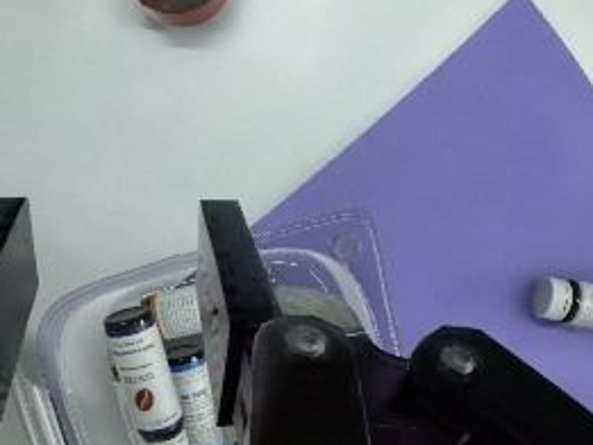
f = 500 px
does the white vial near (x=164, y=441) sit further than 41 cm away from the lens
No
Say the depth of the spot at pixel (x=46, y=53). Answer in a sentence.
From the viewpoint of this photo, the spot at pixel (x=46, y=53) is 24.2 cm away.
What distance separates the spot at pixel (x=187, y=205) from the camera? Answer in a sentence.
The distance from the camera to the spot at pixel (x=187, y=205) is 25.4 cm.
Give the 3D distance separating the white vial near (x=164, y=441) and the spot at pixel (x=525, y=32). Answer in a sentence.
In the real scene, the white vial near (x=164, y=441) and the spot at pixel (x=525, y=32) are separated by 28.4 cm, point to point.
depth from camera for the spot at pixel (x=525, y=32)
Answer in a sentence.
The distance from the camera to the spot at pixel (x=525, y=32) is 25.5 cm.
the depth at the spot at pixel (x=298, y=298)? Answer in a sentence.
The distance from the camera to the spot at pixel (x=298, y=298) is 7.5 cm.
